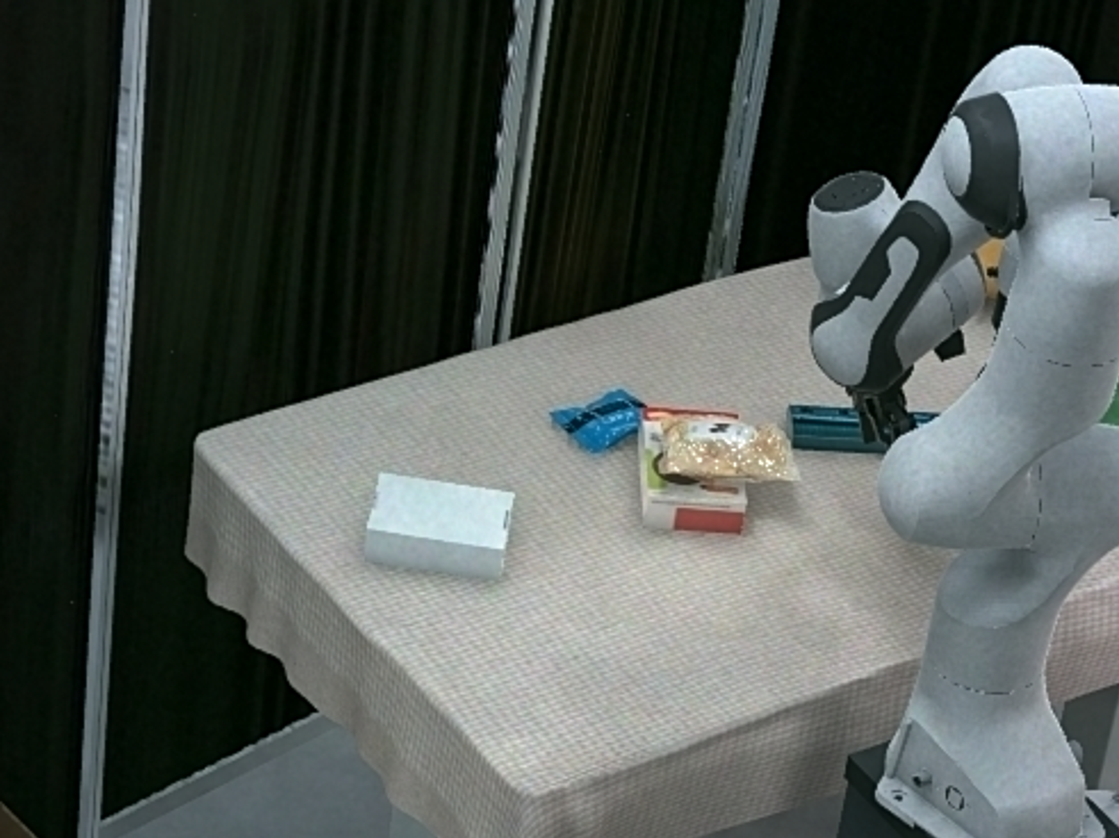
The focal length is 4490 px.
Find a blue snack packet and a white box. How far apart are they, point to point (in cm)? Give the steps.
Blue snack packet: pixel (623, 420), depth ≈ 453.2 cm
White box: pixel (450, 524), depth ≈ 432.0 cm
Offset in the image plane ≈ 19.4 cm
Depth offset = 453.2 − 432.0 = 21.2 cm
Total distance = √(offset in the image plane² + depth offset²) = √(19.4² + 21.2²) = 28.7 cm
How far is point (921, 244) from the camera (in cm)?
395.7
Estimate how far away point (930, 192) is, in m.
3.945
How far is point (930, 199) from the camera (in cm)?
394.6
